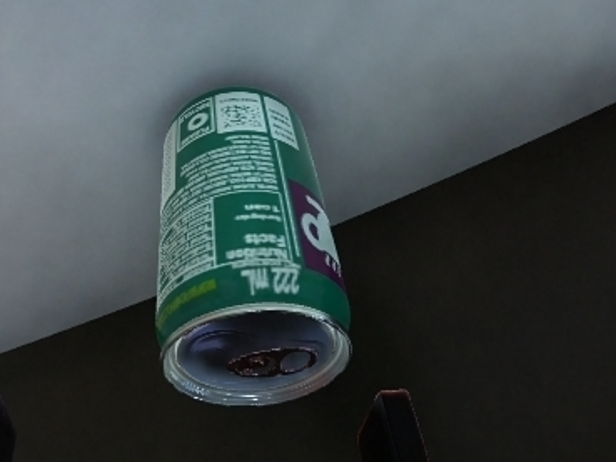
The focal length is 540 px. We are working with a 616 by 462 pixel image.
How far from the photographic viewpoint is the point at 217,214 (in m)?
0.15

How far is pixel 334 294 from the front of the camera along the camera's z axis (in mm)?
143

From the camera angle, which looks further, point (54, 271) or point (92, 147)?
point (54, 271)

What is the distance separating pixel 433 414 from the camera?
0.616 feet

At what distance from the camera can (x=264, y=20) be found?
181 millimetres

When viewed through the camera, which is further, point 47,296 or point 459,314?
point 47,296

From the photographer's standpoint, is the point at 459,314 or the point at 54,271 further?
the point at 54,271

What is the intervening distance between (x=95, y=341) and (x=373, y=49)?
0.21 m

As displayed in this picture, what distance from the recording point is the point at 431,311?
0.21m

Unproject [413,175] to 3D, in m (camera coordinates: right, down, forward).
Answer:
(0.049, -0.025, 0.248)

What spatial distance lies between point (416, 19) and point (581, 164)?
0.10m

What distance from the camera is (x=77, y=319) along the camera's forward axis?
0.29 meters

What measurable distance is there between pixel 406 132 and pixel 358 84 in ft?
0.11

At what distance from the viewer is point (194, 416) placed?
8.87 inches

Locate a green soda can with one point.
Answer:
(232, 145)

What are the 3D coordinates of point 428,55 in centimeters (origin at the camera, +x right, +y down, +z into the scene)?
(4.9, -6.7, 20.2)

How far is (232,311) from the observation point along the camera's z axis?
127mm

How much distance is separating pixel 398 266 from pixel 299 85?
88 mm
